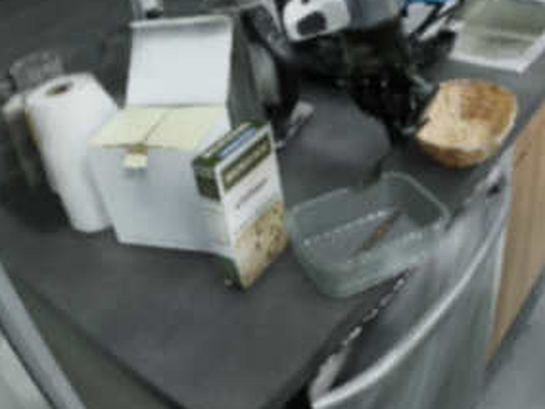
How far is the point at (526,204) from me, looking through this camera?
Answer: approx. 121.8 centimeters
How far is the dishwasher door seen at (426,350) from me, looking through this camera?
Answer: approx. 87.6 centimeters
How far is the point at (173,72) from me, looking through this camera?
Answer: approx. 76.9 centimeters
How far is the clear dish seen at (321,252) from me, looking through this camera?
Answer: approx. 71.3 centimeters
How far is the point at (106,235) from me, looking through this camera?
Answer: approx. 81.8 centimeters
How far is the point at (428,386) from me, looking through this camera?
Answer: approx. 95.1 centimeters
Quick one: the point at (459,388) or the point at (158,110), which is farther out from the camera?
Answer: the point at (459,388)
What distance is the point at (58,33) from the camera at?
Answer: approx. 90.4 centimeters
